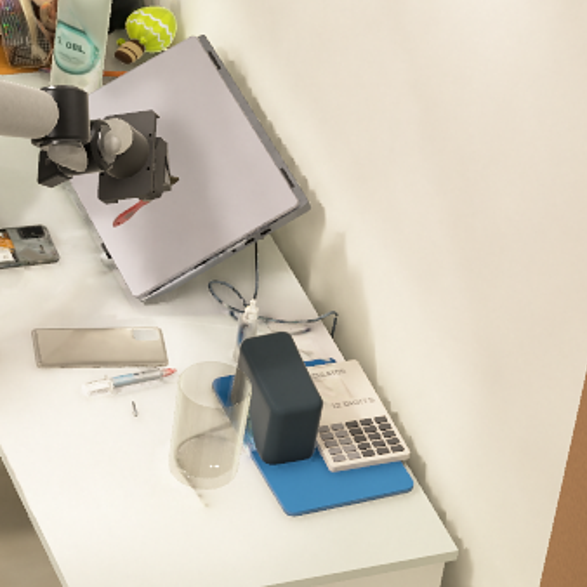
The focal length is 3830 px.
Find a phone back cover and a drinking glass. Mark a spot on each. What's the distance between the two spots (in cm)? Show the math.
Phone back cover: at (110, 346), depth ≈ 452.9 cm
Drinking glass: at (219, 388), depth ≈ 437.2 cm
Gap in the image plane ≈ 15.2 cm
Depth gap = 452.9 - 437.2 = 15.7 cm
Straight-line distance = √(gap in the image plane² + depth gap²) = √(15.2² + 15.7²) = 21.9 cm
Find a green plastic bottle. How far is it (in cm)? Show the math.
Location: (84, 52)
Edge pixels: (55, 26), (107, 32)
Size in the image = √((107 - 55)² + (32 - 26)²) = 52 px
True size ≈ 6.6 cm
Depth = focal length · true size / size in the image = 3830 · 6.6 / 52 = 486.1 cm
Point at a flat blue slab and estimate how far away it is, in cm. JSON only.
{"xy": [327, 490], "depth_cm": 438.6}
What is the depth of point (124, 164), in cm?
423.3
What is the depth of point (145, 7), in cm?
502.6
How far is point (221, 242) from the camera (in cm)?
460.8
